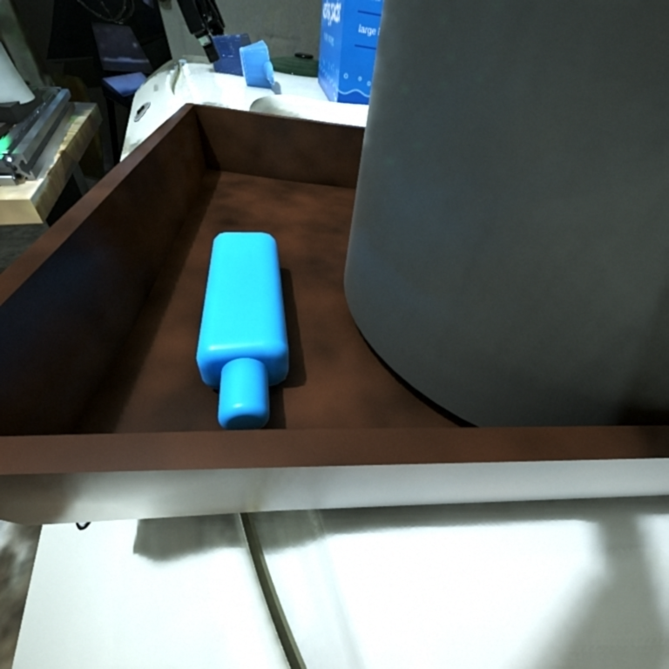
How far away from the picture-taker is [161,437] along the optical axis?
64 mm

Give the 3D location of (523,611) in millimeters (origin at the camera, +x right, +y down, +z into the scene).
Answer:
(54, 79, 93)

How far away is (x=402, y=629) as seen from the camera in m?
0.09

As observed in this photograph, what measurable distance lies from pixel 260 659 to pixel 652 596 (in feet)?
0.38

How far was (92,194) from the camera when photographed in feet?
0.43

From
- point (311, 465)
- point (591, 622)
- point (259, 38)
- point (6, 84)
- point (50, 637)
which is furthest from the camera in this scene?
point (259, 38)

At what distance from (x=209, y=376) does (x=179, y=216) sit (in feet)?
0.45

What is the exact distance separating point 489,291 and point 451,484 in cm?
5.2

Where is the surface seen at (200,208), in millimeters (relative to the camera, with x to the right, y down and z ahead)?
(-94, -88, 228)

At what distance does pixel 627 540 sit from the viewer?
0.11 metres

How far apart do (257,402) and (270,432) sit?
3.6 centimetres

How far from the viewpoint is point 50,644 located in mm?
125

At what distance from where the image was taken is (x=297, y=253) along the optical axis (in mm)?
201

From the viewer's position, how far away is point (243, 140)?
0.869 feet

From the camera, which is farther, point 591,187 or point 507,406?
point 507,406

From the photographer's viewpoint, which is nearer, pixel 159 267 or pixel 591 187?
pixel 591 187

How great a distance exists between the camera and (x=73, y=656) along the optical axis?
11.6cm
